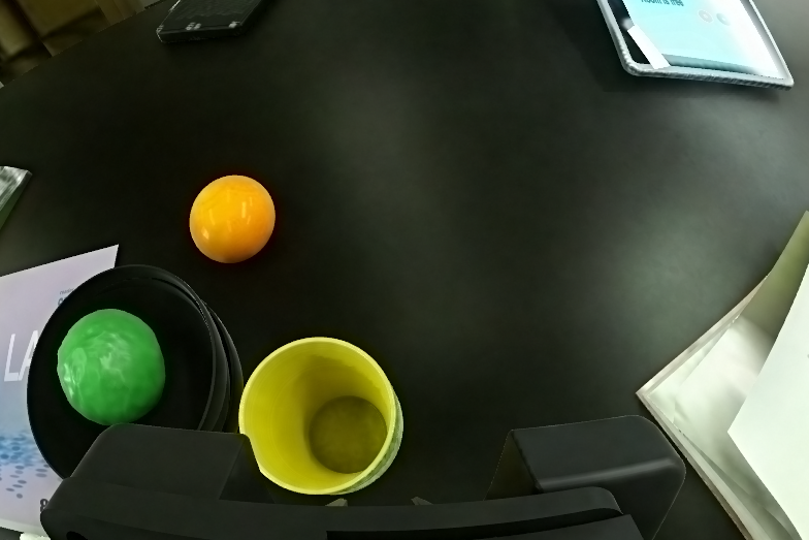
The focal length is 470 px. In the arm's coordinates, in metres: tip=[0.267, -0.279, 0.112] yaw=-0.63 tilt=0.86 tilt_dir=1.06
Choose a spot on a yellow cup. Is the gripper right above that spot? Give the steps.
Yellow cup: at (297, 423)
Where the gripper would land: (413, 501)
Error right in the picture ≈ -0.065 m
Error up in the picture ≈ 0.049 m
Picture right, in the arm's axes = (cos(yaw), sin(yaw)) = (cos(-0.63), sin(-0.63)) = (0.808, -0.589)
Picture up, in the arm's axes = (-sin(yaw), cos(yaw)) = (0.589, 0.808)
Move = error right × picture right + error up × picture up = -0.065 × (0.808, -0.589) + 0.049 × (0.589, 0.808) = (-0.024, 0.078) m
Target = tip + move = (0.267, -0.279) + (-0.024, 0.078) = (0.243, -0.201) m
Length of the move = √((-0.024)² + 0.078²) = 0.082 m
Lined up (within 0.02 m)? 0.082 ≥ 0.02, so no
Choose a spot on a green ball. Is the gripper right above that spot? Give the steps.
Green ball: at (103, 351)
Where the gripper would land: (413, 501)
Error right in the picture ≈ -0.181 m
Error up in the picture ≈ 0.081 m
Picture right, in the arm's axes = (cos(yaw), sin(yaw)) = (cos(-0.63), sin(-0.63)) = (0.808, -0.589)
Picture up, in the arm's axes = (-sin(yaw), cos(yaw)) = (0.589, 0.808)
Move = error right × picture right + error up × picture up = -0.181 × (0.808, -0.589) + 0.081 × (0.589, 0.808) = (-0.099, 0.172) m
Target = tip + move = (0.267, -0.279) + (-0.099, 0.172) = (0.168, -0.107) m
Length of the move = √((-0.099)² + 0.172²) = 0.198 m
Lined up (within 0.02 m)? 0.198 ≥ 0.02, so no
